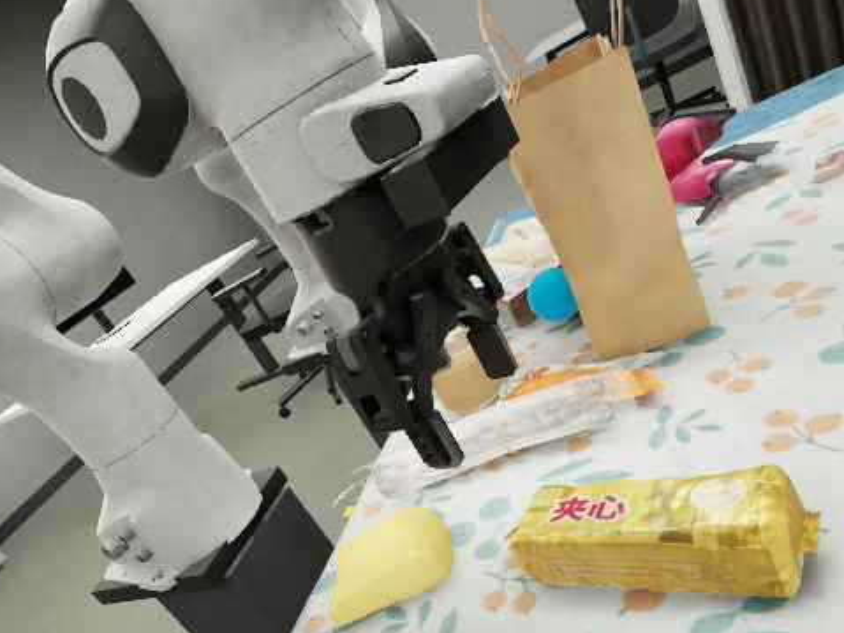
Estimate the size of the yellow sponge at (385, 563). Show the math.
Actual size ≈ 10.0 cm
Endpoints: (335, 588), (448, 532)
Size in pixels = √((448 − 335)² + (588 − 532)²) = 126 px
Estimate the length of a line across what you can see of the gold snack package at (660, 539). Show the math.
Actual size ≈ 6.6 cm
Endpoints: (658, 590), (663, 478)
Size in pixels = √((663 − 658)² + (590 − 478)²) = 112 px
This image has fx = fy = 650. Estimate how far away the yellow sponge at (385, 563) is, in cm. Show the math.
Depth = focal length × actual size / size in pixels = 650 × 10.0 / 126 = 51.6 cm
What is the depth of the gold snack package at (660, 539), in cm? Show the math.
Depth = focal length × actual size / size in pixels = 650 × 6.6 / 112 = 38.3 cm
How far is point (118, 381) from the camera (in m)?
0.647
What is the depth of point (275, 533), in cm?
74.7
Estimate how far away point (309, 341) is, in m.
1.134
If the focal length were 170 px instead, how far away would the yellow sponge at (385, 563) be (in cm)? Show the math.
Depth = focal length × actual size / size in pixels = 170 × 10.0 / 126 = 13.5 cm
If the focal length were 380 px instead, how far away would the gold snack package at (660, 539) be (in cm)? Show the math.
Depth = focal length × actual size / size in pixels = 380 × 6.6 / 112 = 22.4 cm
